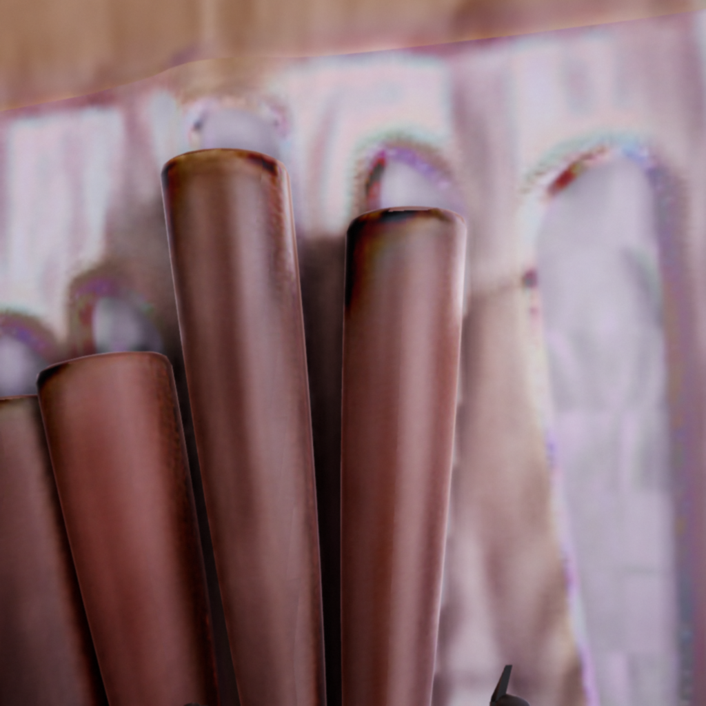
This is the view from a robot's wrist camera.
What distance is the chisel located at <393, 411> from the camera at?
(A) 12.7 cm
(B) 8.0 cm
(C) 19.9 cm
A
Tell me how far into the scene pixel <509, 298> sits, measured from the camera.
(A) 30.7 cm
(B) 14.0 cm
B
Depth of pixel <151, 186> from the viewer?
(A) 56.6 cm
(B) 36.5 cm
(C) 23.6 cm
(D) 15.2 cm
D
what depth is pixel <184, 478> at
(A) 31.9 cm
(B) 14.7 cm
B
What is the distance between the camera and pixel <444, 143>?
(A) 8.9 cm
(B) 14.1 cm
B
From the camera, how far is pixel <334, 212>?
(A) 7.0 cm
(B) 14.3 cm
B
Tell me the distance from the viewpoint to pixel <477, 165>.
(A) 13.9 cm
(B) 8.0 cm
A
